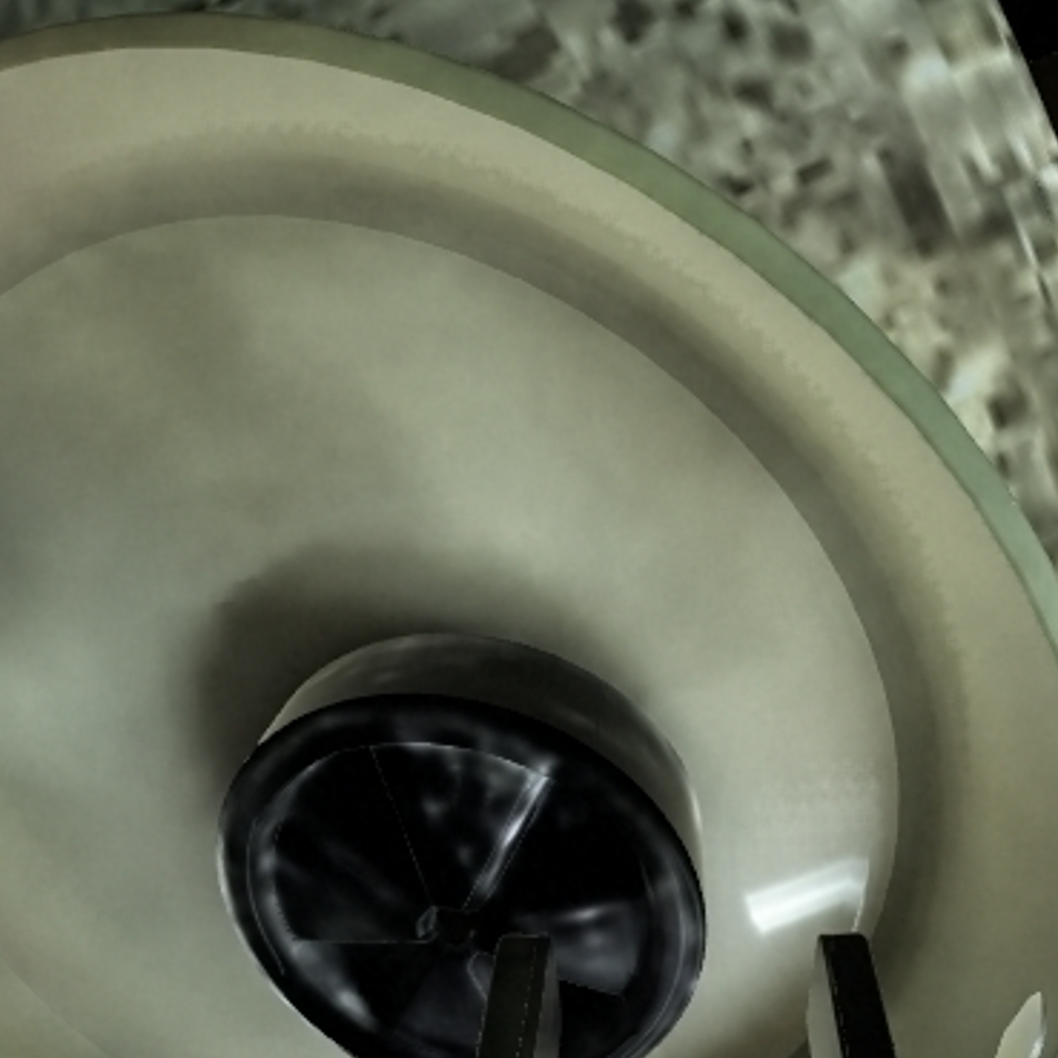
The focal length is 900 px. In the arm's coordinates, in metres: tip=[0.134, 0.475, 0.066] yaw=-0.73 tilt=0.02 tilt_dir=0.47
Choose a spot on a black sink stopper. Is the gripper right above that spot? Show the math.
Black sink stopper: at (379, 807)
Where the gripper would land: (682, 907)
Offset right in the picture ≈ -0.053 m
Offset up in the picture ≈ 0.011 m
Picture right, in the arm's axes = (cos(yaw), sin(yaw)) = (cos(-0.73), sin(-0.73)) = (0.745, -0.667)
Picture up, in the arm's axes = (-sin(yaw), cos(yaw)) = (0.667, 0.745)
Move = offset right * picture right + offset up * picture up = -0.053 * (0.745, -0.667) + 0.011 * (0.667, 0.745) = (-0.032, 0.044) m
New position = tip + move = (0.134, 0.475) + (-0.032, 0.044) = (0.102, 0.519) m
Distance to move = sqrt((-0.032)^2 + 0.044^2) = 0.054 m
Lined up (within 0.02 m)? 0.054 >= 0.02, so no
